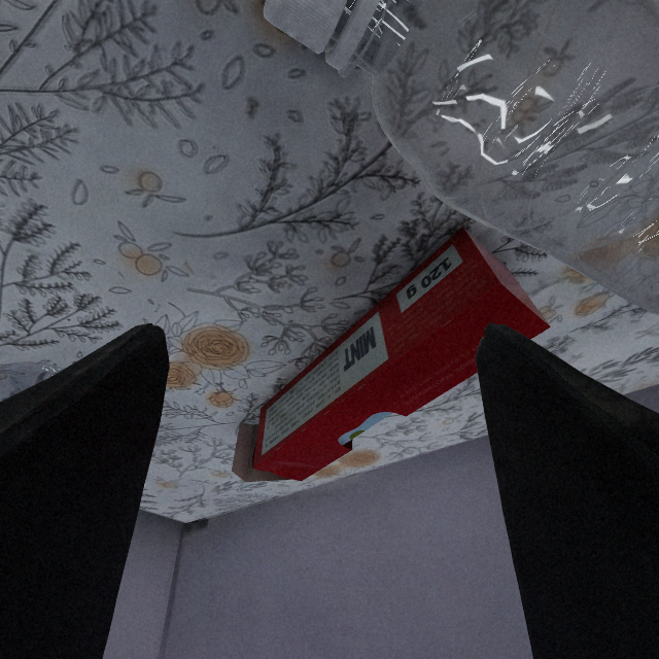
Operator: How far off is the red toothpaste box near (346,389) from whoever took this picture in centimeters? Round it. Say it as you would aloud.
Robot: nineteen centimetres
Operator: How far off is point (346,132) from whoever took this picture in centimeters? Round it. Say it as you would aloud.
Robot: fourteen centimetres
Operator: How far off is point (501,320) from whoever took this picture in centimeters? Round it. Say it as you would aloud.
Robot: fifteen centimetres
